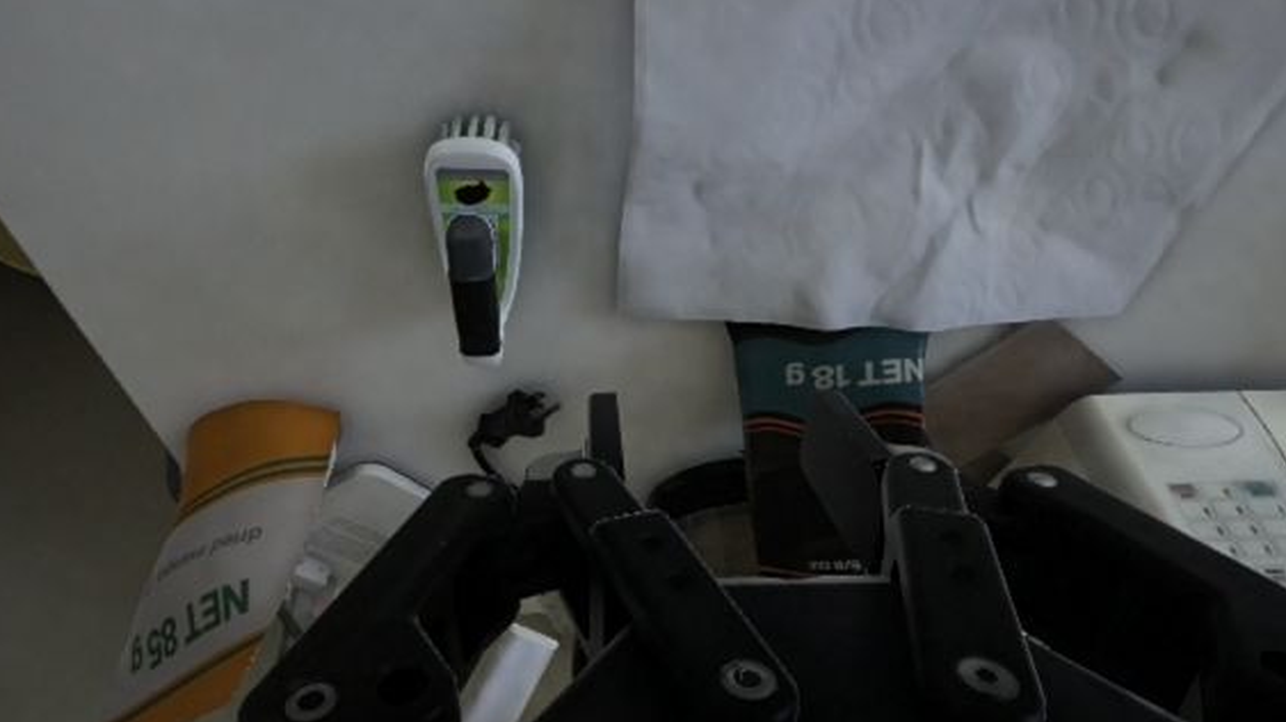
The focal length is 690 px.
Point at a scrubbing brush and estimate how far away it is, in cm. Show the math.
Location: (480, 275)
Edge pixels: (473, 114), (473, 367)
Span in pixels = 367 - 114 = 253 px
Real span ~ 10.6 cm
Distance = focal length * real span / span in pixels = 690 * 10.6 / 253 = 28.9 cm
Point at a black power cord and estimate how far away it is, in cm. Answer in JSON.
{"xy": [526, 423], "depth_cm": 42.1}
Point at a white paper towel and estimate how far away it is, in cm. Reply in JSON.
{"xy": [910, 140], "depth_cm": 30.4}
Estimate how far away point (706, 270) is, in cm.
34.6
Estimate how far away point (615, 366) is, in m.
0.418
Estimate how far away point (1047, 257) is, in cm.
34.5
